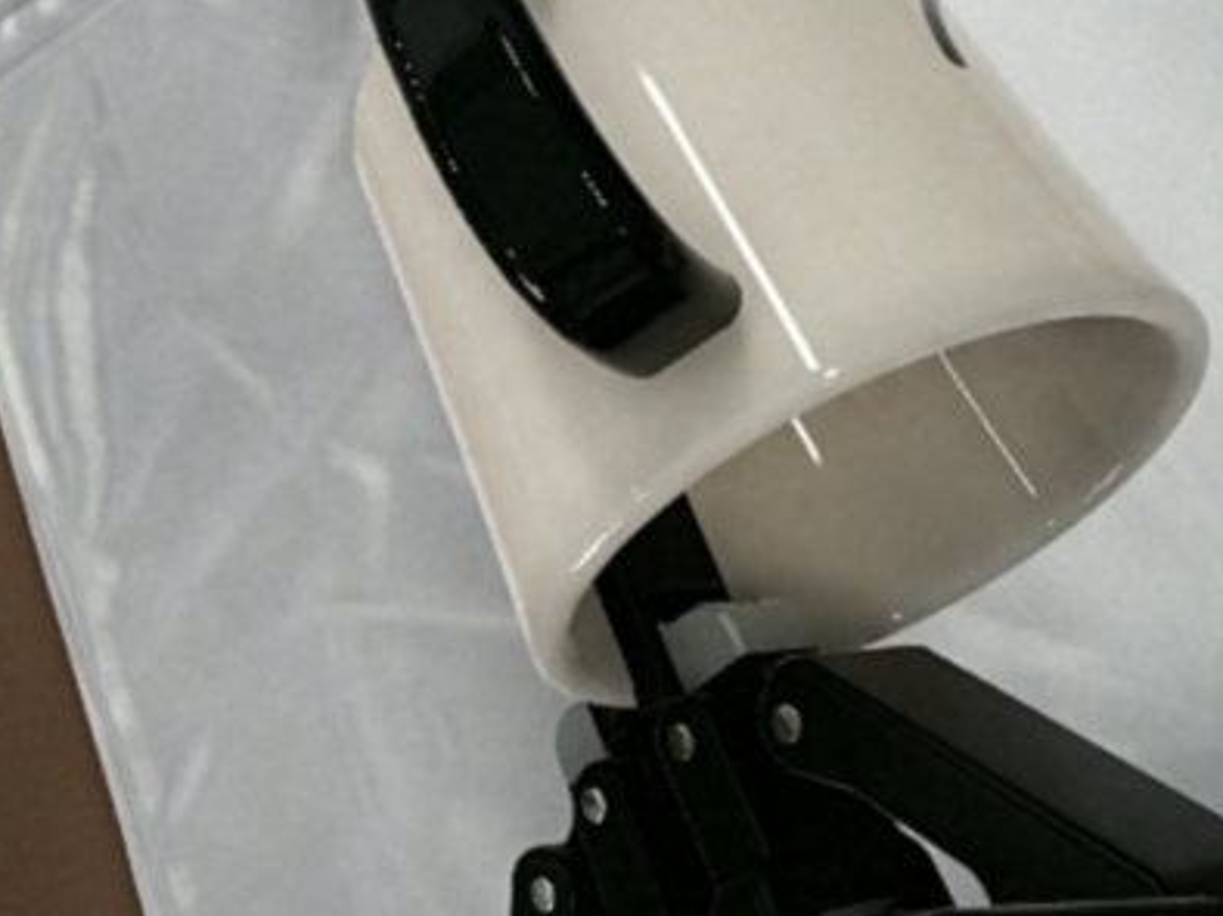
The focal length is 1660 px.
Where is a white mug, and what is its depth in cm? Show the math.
Location: (699, 175)
Endpoints: (422, 345), (1042, 121)
Span in the image = √((1042 − 422)² + (345 − 121)²) = 659 px
Real span ≈ 8.4 cm
Distance = focal length × real span ÷ span in the image = 1660 × 8.4 ÷ 659 = 21.2 cm
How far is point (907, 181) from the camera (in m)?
0.188
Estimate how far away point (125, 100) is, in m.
0.646
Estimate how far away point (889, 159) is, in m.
0.190
